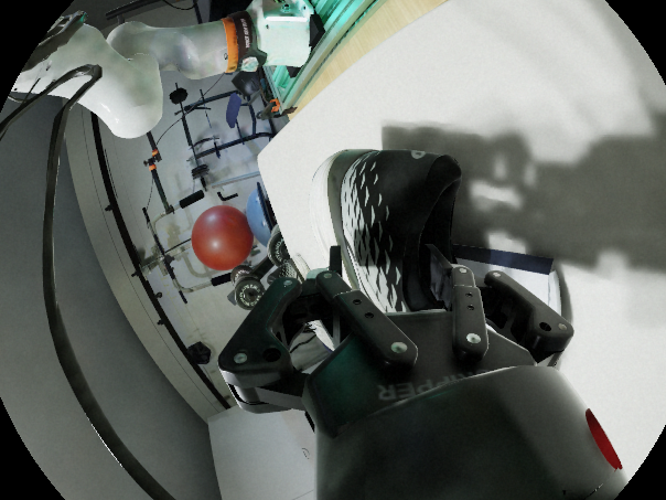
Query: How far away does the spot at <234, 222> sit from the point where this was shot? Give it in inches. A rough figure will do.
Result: Maybe 76 in.
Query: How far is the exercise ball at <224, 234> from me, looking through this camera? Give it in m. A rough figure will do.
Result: It's 1.85 m away.
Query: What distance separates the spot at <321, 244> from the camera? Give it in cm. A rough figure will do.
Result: The spot at <321, 244> sits about 20 cm away.
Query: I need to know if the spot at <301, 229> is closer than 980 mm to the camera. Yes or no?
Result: yes
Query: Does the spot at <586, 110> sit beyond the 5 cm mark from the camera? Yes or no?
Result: yes
